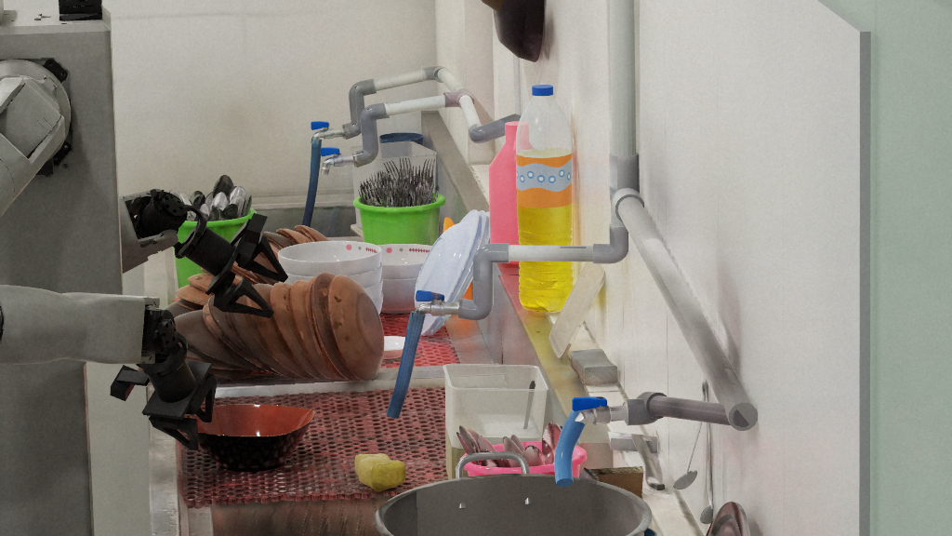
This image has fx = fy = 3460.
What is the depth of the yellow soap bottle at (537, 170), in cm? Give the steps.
Physical span ≈ 8.4 cm
Edge pixels: (516, 170), (572, 170)
Span in pixels = 572 - 516 = 56 px
Distance = focal length · physical span / span in pixels = 3460 · 8.4 / 56 = 519.0 cm
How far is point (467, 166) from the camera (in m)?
6.36
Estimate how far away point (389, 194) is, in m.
6.14
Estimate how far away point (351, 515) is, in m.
4.88
